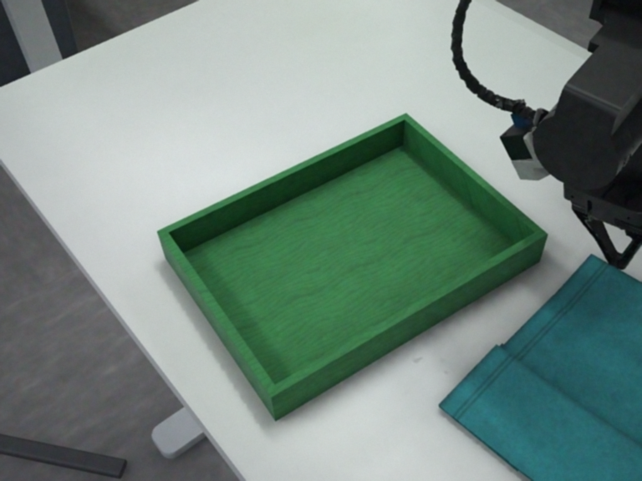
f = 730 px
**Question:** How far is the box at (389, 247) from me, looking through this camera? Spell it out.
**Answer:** six hundred eighty-nine millimetres

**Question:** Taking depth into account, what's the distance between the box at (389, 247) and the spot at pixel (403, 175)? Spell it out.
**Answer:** ninety-eight millimetres

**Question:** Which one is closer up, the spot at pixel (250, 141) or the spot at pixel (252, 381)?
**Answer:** the spot at pixel (252, 381)

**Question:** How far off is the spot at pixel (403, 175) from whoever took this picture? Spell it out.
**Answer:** seven hundred fifty-one millimetres

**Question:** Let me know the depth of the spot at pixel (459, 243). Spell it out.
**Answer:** six hundred eighty-nine millimetres

